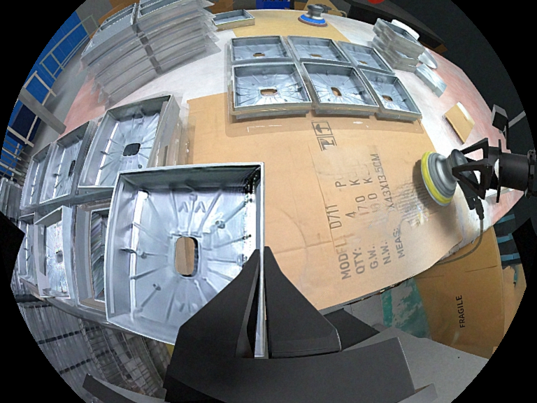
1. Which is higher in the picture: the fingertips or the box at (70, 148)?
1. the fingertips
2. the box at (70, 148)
2
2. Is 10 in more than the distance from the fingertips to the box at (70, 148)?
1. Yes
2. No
2
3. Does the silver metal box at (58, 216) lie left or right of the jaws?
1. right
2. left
2
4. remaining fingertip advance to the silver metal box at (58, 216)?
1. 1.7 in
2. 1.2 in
1
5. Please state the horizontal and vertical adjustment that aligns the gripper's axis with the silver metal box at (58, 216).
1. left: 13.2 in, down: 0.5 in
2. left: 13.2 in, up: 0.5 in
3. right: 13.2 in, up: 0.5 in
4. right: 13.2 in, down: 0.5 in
1
